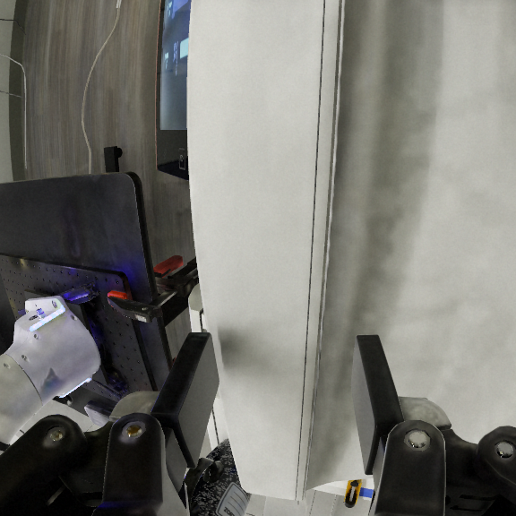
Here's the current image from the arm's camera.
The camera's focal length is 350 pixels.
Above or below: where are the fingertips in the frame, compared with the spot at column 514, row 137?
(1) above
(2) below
(2)
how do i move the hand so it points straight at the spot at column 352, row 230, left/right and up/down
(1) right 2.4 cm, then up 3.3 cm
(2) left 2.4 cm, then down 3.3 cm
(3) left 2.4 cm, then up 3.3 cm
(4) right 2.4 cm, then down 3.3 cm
(1)
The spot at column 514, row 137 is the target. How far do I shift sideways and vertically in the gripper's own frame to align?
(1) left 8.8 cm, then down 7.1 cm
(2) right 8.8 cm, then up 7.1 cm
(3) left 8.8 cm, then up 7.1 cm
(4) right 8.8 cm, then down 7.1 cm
(2)
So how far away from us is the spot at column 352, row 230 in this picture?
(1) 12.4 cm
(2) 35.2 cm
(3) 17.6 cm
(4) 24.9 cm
(1)
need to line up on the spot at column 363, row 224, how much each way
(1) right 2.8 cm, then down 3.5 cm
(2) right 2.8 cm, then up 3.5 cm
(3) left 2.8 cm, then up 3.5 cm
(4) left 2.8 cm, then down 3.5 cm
(2)
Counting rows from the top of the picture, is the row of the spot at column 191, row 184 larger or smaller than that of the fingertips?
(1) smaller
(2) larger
(1)
